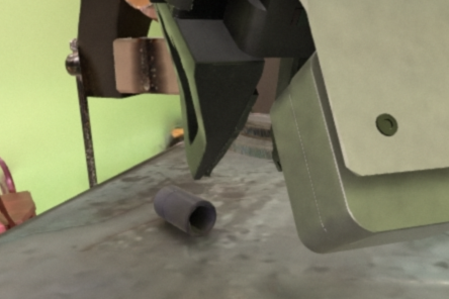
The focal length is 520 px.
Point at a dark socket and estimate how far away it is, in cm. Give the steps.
Location: (193, 206)
Endpoints: (177, 226), (193, 194)
Size in pixels = √((193 − 177)² + (226 − 194)²) = 36 px
Real size ≈ 1.8 cm
Distance from the camera = focal length × real size ÷ size in pixels = 520 × 1.8 ÷ 36 = 26.0 cm
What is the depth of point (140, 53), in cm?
48.2
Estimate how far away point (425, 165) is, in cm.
10.4
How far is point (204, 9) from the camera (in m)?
0.15
